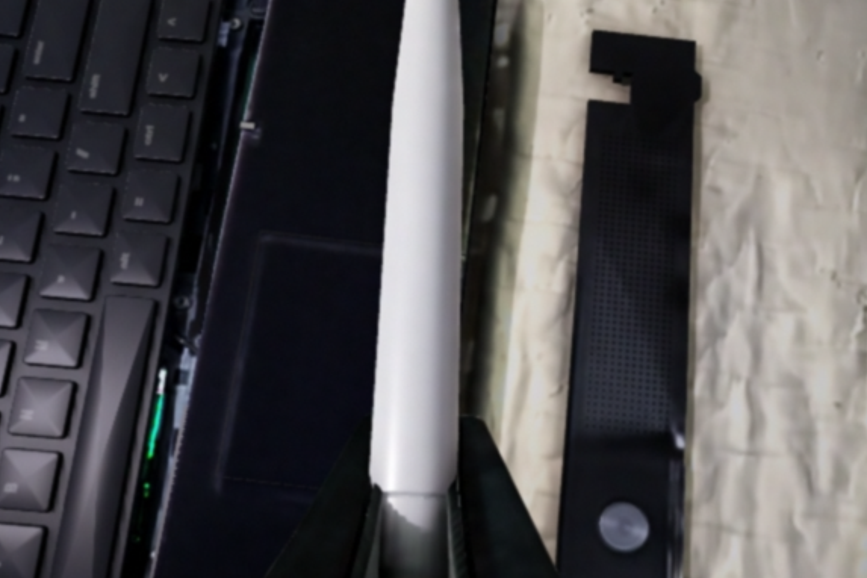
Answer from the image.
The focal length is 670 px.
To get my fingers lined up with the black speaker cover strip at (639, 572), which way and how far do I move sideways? 64 millimeters to the right.
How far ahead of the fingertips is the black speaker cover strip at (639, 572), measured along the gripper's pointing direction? 45 millimeters.
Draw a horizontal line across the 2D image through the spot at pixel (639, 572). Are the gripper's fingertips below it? No.
